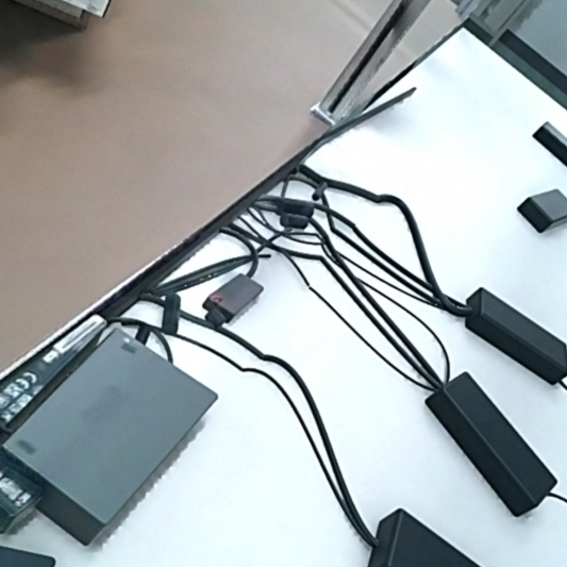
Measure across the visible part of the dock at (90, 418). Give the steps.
Actual size ≈ 9.9 cm
Edges: (55, 388), (152, 473)
Apparent size = √((152 − 55)² + (473 − 388)²) = 129 px
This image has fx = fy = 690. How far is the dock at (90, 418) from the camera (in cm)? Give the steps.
Distance from the camera = focal length × actual size / apparent size = 690 × 9.9 / 129 = 53.0 cm
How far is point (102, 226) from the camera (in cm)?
69.1
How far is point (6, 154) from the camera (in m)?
0.688
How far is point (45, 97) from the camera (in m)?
0.778
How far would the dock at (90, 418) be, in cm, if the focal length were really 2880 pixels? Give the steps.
Distance from the camera = focal length × actual size / apparent size = 2880 × 9.9 / 129 = 221.0 cm
